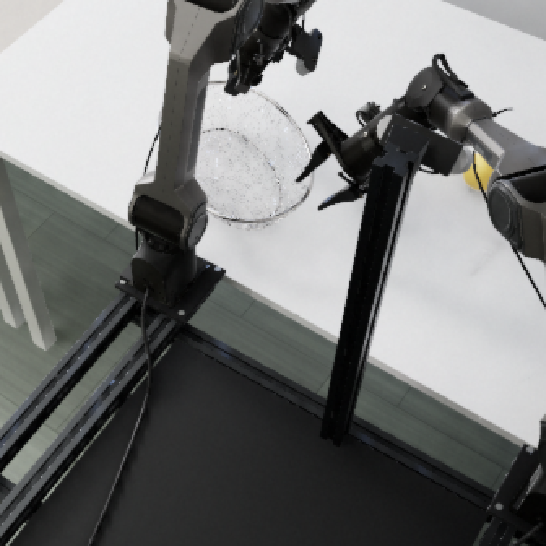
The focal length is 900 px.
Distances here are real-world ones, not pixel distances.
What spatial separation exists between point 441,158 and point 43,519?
0.672m

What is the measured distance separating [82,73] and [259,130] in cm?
34.1

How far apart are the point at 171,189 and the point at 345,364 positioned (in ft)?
1.052

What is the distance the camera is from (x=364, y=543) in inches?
44.04

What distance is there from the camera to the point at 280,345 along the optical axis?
216.3 centimetres

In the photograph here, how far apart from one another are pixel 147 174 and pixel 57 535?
48.4cm

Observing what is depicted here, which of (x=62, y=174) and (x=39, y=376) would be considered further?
(x=39, y=376)

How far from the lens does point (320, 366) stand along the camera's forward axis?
2.132 m

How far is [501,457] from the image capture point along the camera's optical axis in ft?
6.593

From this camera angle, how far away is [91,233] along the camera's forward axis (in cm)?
235.2

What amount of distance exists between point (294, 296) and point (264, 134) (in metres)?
0.334

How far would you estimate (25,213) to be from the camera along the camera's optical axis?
238.4cm

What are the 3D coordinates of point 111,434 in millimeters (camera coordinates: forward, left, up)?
(1194, 219, -219)

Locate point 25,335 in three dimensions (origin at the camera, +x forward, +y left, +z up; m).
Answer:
(2.149, 0.606, -0.151)

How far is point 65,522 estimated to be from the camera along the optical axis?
1114 mm

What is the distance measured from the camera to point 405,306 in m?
1.323

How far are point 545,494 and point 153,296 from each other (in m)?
0.580

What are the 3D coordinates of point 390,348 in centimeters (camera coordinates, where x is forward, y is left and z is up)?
(127.7, -16.4, -10.7)

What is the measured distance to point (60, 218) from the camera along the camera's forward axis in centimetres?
237.8
